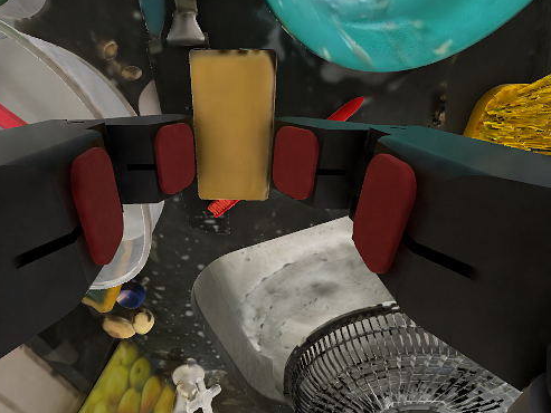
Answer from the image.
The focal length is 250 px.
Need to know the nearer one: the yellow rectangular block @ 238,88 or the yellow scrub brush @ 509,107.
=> Comparing the yellow rectangular block @ 238,88 and the yellow scrub brush @ 509,107, the smaller distance from the camera belongs to the yellow rectangular block.
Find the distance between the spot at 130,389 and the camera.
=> The camera's distance to the spot at 130,389 comes out to 318mm.
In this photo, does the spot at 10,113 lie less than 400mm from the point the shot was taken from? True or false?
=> True.
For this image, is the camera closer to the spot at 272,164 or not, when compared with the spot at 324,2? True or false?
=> True.
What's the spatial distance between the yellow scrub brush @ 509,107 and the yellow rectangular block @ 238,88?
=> In the real scene, the yellow scrub brush @ 509,107 and the yellow rectangular block @ 238,88 are separated by 237mm, point to point.
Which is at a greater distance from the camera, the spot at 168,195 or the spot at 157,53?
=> Looking at the spot at 168,195 and the spot at 157,53, the one further back is the spot at 157,53.
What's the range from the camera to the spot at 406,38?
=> The depth at the spot at 406,38 is 209mm.
